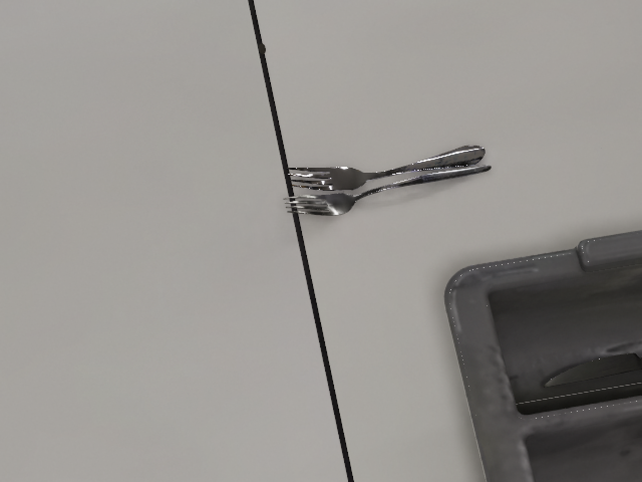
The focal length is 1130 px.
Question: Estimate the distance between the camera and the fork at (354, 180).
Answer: 1.080 m

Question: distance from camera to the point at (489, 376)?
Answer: 0.882 m

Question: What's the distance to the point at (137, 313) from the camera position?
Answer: 1.030 m

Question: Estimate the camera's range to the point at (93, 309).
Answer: 1.033 m

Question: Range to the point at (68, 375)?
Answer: 1.005 m

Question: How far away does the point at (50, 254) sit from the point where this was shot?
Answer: 1.060 m

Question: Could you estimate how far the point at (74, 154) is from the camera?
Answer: 1.110 m

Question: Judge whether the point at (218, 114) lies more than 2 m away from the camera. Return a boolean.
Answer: false

